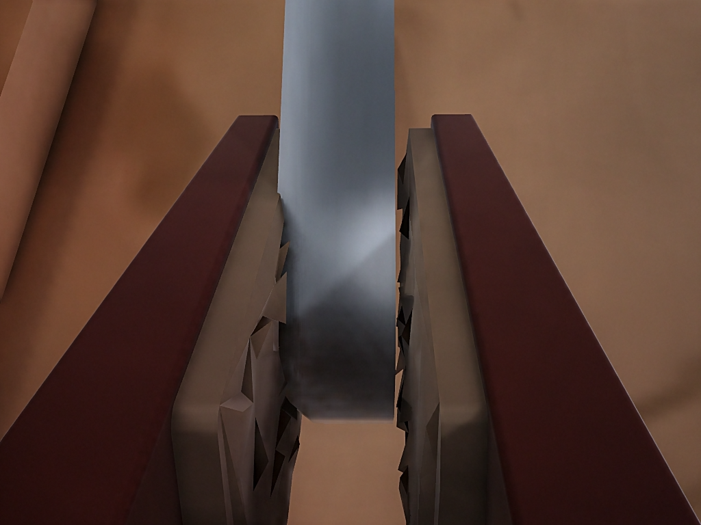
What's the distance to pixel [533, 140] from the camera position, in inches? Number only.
6.1

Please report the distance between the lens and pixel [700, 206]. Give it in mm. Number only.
148

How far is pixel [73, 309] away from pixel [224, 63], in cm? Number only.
5.9

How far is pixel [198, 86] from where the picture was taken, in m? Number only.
0.163

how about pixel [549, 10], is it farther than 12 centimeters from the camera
Yes

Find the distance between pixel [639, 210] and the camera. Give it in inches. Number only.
5.8

